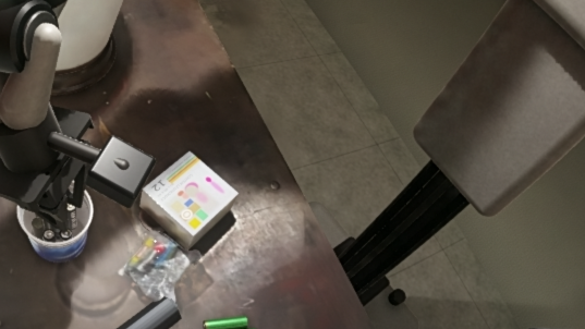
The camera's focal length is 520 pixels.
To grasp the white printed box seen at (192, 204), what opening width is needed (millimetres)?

Looks like 101 millimetres.

